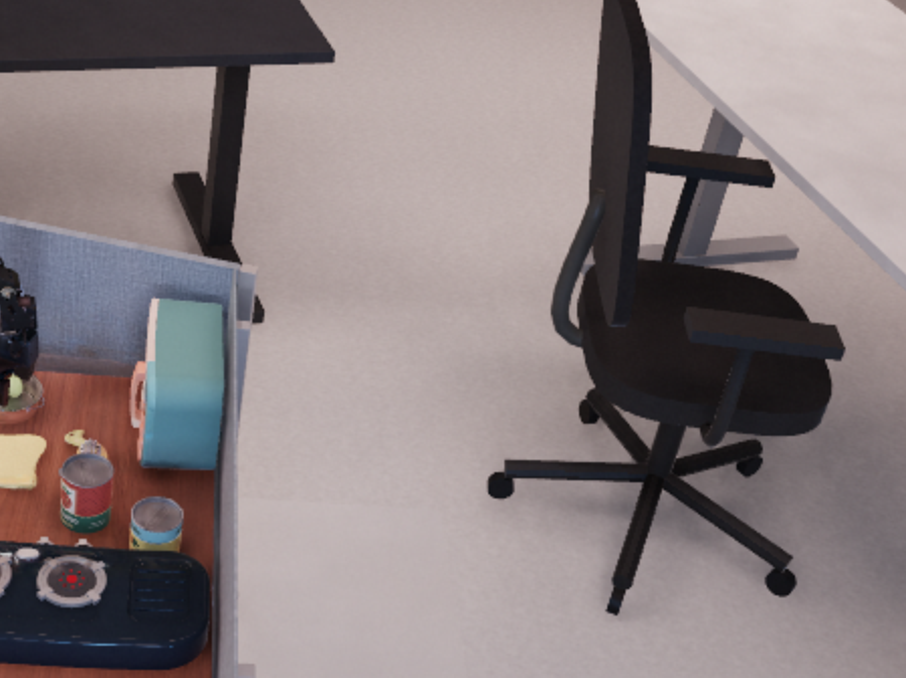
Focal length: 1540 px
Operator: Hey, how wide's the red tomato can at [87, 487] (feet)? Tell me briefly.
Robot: The red tomato can at [87, 487] measures 0.2 feet across.
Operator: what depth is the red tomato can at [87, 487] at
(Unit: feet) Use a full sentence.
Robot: From where the picture was taken, the red tomato can at [87, 487] is about 6.3 feet away.
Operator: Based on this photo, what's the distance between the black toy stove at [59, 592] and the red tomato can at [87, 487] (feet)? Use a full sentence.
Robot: The vector from the black toy stove at [59, 592] to the red tomato can at [87, 487] has a length of 0.5 feet.
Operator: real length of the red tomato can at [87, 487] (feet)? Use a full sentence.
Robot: The estimated length of the red tomato can at [87, 487] is 0.3 feet.
